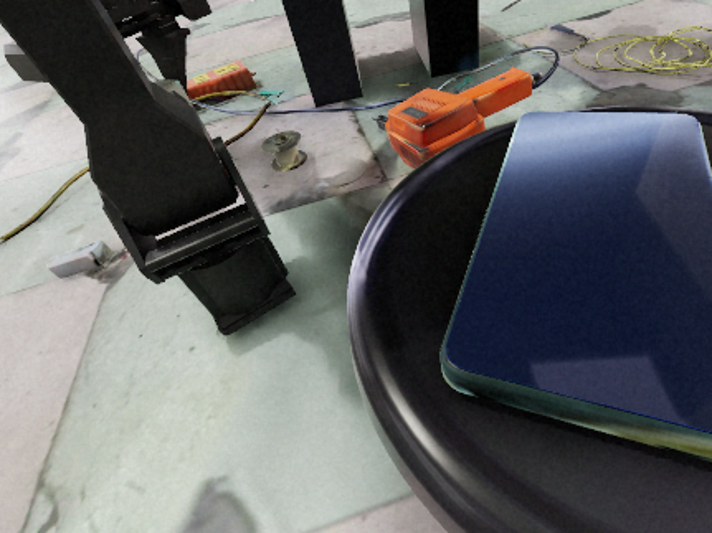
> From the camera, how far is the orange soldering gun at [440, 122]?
0.351 m
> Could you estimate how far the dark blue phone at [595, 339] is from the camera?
0.104 m
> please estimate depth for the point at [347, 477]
0.225 m
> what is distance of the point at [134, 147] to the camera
0.241 m
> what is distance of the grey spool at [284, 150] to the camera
0.476 m
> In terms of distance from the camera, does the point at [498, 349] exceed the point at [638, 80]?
no
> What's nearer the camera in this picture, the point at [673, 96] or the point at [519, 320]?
the point at [519, 320]
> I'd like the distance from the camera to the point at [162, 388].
0.304 m
